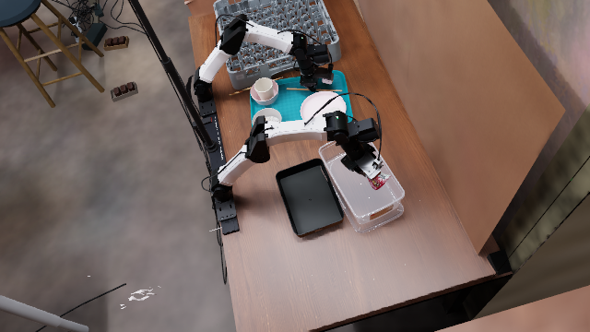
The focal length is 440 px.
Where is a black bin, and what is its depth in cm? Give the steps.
Location: (298, 184)
Edge pixels: (285, 206), (333, 188)
Apparent span = √((333 - 285)² + (206 - 188)²) = 51 px
Actual span ≈ 18.8 cm
Distance from the camera = focal length × actual span / apparent span = 440 × 18.8 / 51 = 162.2 cm
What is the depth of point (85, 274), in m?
2.431
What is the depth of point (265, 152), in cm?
131.3
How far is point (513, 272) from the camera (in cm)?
136.8
